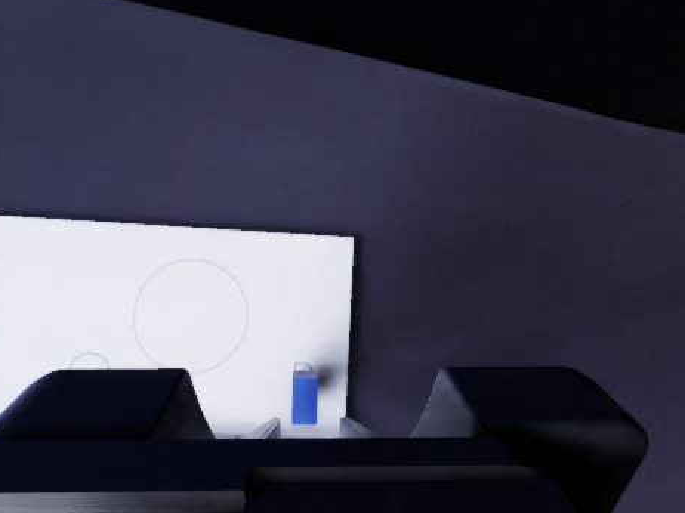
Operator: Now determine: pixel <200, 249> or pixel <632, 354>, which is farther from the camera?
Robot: pixel <632, 354>
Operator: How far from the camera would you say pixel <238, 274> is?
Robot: around 0.186 m
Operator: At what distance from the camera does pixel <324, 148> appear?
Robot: around 0.205 m
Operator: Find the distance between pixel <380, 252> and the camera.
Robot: around 0.204 m
